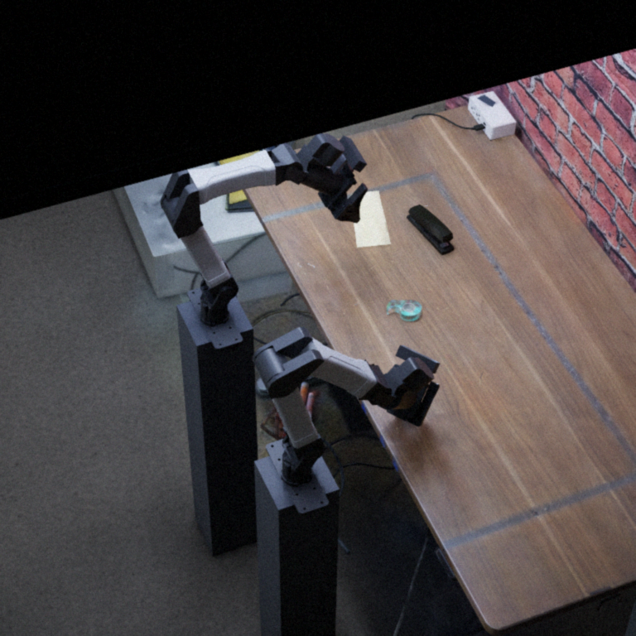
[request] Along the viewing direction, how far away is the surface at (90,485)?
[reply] Approximately 14.3 ft.
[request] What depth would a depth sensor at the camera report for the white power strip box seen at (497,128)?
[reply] Approximately 13.3 ft.
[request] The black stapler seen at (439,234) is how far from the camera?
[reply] Approximately 12.3 ft.
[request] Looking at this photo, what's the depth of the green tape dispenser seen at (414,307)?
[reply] Approximately 11.9 ft.
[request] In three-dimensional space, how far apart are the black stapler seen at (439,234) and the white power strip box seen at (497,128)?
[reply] Approximately 1.5 ft.
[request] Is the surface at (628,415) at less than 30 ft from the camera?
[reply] Yes.
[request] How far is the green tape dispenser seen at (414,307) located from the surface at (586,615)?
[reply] Approximately 3.4 ft.
